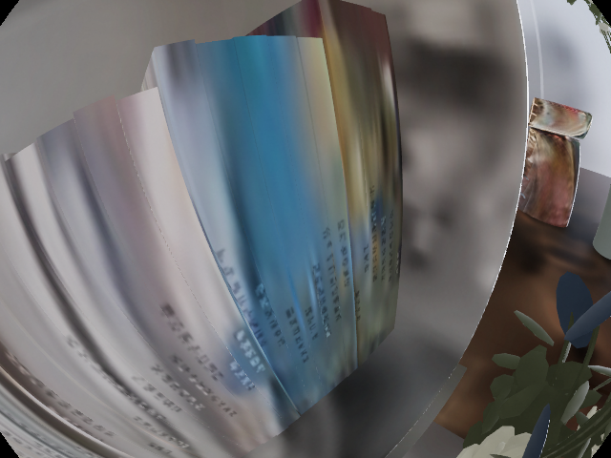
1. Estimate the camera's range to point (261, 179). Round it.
~9 cm.
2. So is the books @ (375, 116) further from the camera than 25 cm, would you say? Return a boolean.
False
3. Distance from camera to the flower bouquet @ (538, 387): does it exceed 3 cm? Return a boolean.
True
